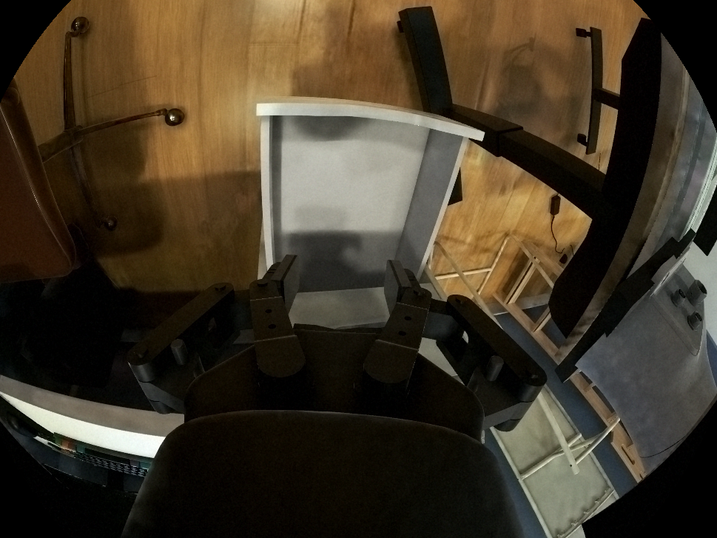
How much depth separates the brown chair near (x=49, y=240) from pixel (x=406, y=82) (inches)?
about 17.1in
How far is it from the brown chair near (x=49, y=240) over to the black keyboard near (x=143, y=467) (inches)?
about 17.4in
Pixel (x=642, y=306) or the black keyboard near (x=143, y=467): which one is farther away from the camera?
the black keyboard near (x=143, y=467)
